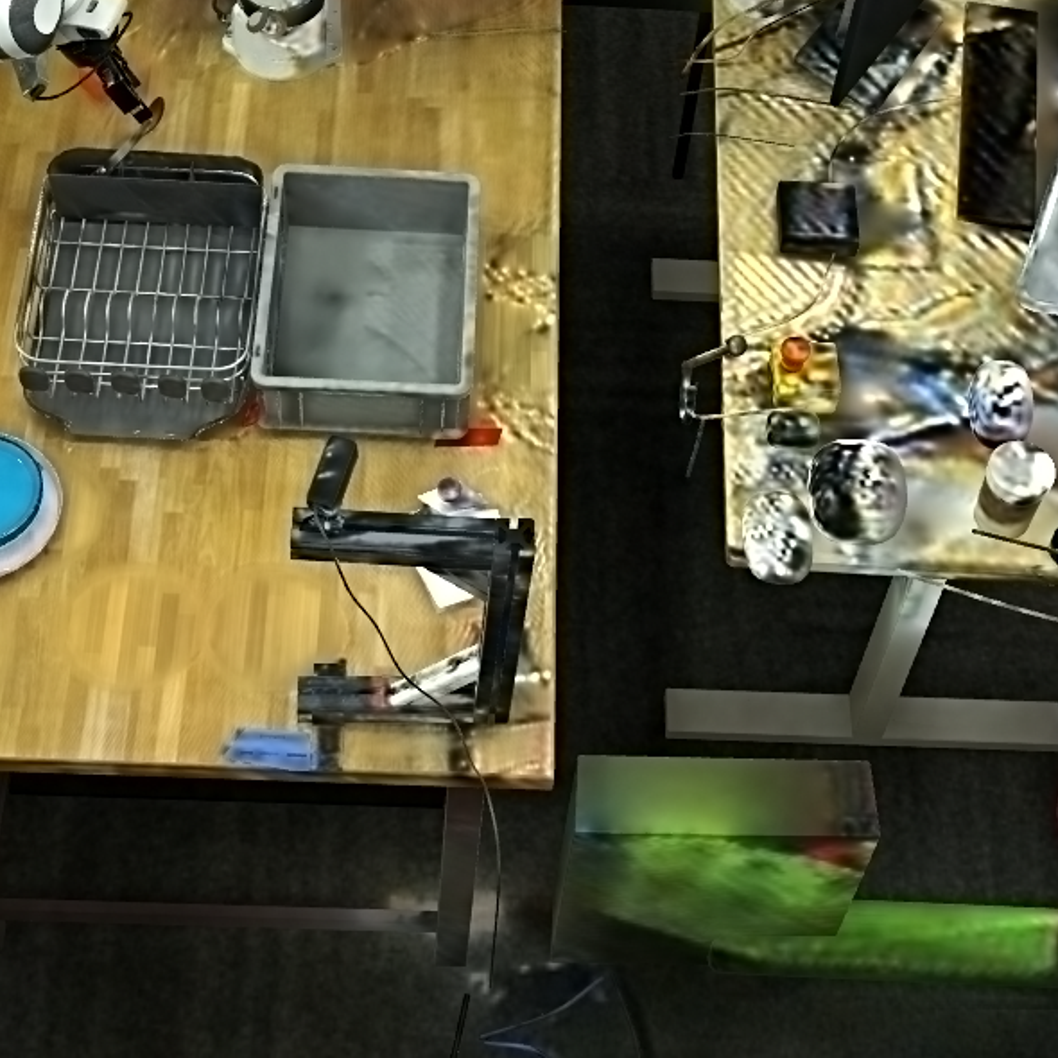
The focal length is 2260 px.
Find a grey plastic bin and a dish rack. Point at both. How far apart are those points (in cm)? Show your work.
Grey plastic bin: pixel (406, 239), depth ~ 335.5 cm
Dish rack: pixel (130, 298), depth ~ 315.3 cm
Offset in the image plane ~ 38.4 cm
Depth offset = 335.5 - 315.3 = 20.2 cm
Total distance = sqrt(offset in the image plane**2 + depth offset**2) = sqrt(38.4**2 + 20.2**2) = 43.4 cm
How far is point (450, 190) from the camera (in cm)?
329.2
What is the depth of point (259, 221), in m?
3.264
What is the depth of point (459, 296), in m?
3.298
